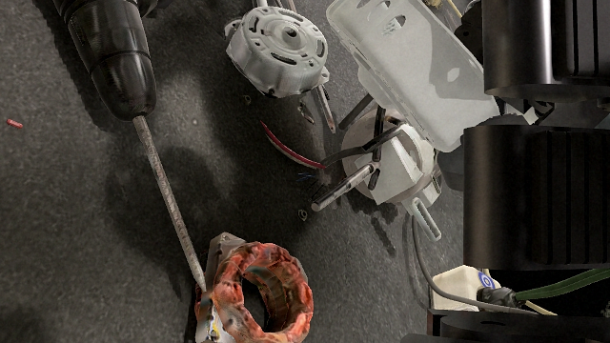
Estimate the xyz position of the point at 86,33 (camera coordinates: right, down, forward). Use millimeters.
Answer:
(-130, -82, 357)

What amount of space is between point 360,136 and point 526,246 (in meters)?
0.408

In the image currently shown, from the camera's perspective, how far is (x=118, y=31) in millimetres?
357

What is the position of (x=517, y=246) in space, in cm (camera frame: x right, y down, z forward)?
(3.3, 1.2, 9.2)

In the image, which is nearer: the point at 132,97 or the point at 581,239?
the point at 581,239

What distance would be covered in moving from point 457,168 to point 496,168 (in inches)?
6.61

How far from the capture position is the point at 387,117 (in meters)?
0.482

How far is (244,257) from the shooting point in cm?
35.7

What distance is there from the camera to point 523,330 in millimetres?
70

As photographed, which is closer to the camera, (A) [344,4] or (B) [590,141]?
(B) [590,141]

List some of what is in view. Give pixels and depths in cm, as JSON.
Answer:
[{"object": "motor component", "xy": [368, 163], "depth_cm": 47.9}, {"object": "green cord", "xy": [534, 294], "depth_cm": 48.8}, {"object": "black cordless drill", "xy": [107, 33], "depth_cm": 35.5}]

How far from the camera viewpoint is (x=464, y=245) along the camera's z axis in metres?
0.099

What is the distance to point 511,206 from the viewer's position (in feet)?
0.304

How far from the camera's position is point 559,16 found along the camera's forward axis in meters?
0.090

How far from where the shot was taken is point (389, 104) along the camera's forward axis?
9.61 inches

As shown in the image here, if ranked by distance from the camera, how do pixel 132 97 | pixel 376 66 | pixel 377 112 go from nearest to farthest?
pixel 376 66 < pixel 132 97 < pixel 377 112

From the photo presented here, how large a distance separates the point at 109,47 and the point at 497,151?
307 mm

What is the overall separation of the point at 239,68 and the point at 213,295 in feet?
0.679
